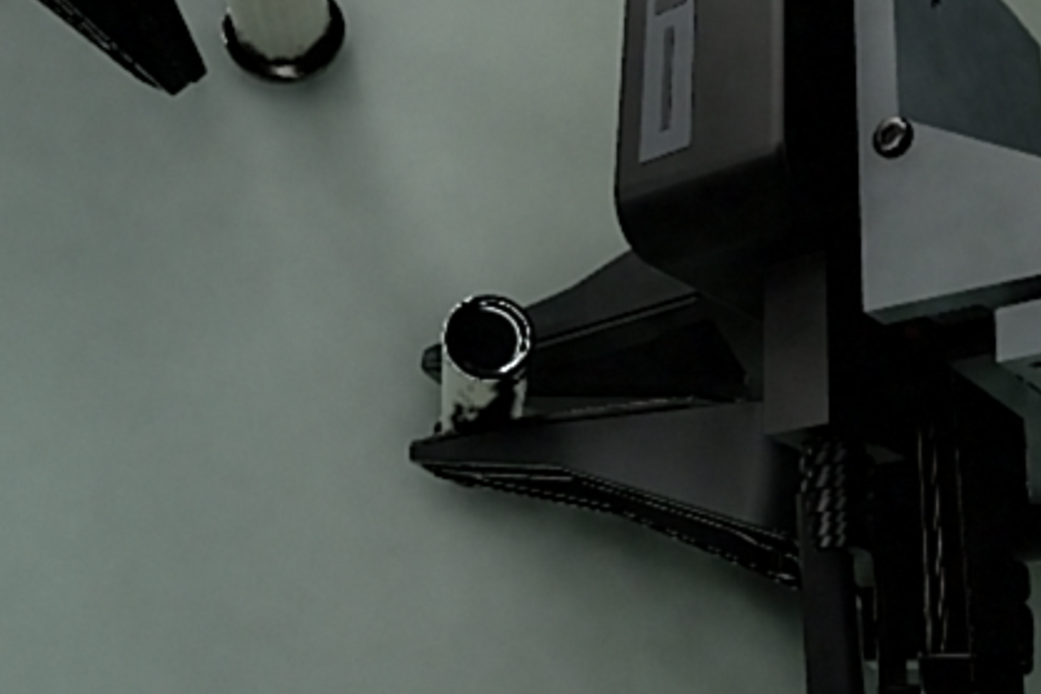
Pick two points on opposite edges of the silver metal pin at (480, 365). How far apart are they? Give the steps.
Physical size: about 1.3 cm
Endpoints: (441, 362), (528, 370)
Apparent size = sqrt((528 - 441)^2 + (370 - 362)^2) = 87 px
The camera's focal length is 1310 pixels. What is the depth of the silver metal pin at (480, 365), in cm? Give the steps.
Depth = focal length * physical size / apparent size = 1310 * 1.3 / 87 = 19.6 cm
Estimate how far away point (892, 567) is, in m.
0.20
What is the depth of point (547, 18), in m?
0.30
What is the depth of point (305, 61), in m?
0.28
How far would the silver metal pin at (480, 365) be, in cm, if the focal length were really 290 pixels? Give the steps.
Depth = focal length * physical size / apparent size = 290 * 1.3 / 87 = 4.3 cm
